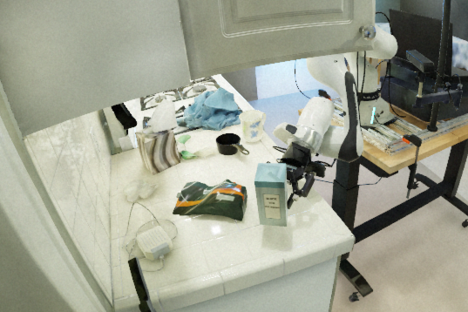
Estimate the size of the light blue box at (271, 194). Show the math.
Actual span: about 15.4 cm
Edge pixels: (270, 163), (272, 225)
Span in pixels = sqrt((272 - 270)^2 + (225 - 163)^2) = 62 px
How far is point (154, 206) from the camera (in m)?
1.015
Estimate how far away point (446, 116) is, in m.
1.286
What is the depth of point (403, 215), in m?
1.880
